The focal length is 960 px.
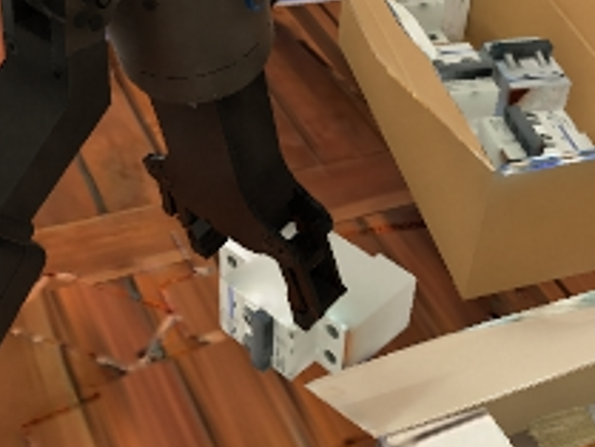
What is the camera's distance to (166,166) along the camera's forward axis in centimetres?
42.2

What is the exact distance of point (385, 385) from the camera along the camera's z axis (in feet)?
1.39

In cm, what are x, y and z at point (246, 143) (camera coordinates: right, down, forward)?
(-1.9, -3.0, 37.3)

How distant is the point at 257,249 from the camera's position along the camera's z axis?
41.5 cm

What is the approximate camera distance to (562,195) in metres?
0.51

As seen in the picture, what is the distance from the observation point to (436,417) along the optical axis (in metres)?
0.37

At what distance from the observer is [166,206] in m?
0.47

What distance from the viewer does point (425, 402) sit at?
0.39 metres

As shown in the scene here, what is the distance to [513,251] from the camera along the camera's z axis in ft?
1.74

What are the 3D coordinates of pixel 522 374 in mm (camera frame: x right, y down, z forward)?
(96, 64, 401)

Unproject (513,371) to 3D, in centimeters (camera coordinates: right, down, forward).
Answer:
(9.3, 6.4, 40.6)

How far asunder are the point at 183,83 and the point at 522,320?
242 mm

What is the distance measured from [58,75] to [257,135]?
0.10 metres

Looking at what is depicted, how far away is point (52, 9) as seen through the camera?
0.29 meters
